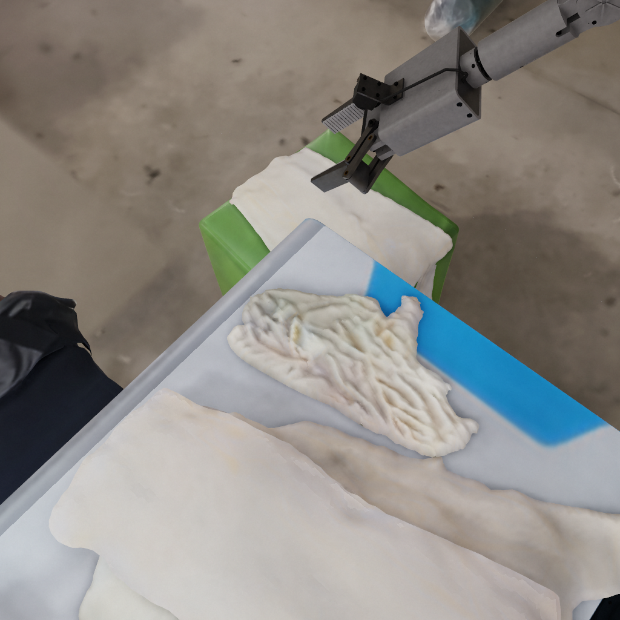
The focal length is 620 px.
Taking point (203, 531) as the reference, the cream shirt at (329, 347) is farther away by 14.8 centimeters.
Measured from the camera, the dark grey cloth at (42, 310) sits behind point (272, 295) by 34.4 centimeters.
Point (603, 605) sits 107.9 centimeters from the camera.
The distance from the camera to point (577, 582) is 60.8 centimeters.
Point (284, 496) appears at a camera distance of 59.2 centimeters.
